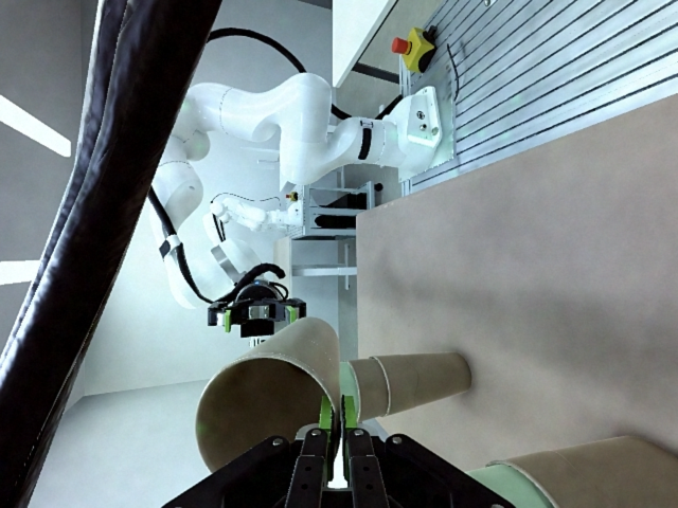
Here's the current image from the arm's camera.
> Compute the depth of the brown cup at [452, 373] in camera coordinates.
464 mm
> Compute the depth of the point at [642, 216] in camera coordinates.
273 mm
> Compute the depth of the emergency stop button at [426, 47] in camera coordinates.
747 mm
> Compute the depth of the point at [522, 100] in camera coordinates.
534 mm
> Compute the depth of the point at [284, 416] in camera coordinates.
249 mm
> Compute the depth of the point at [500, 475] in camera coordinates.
218 mm
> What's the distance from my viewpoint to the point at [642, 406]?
274 mm
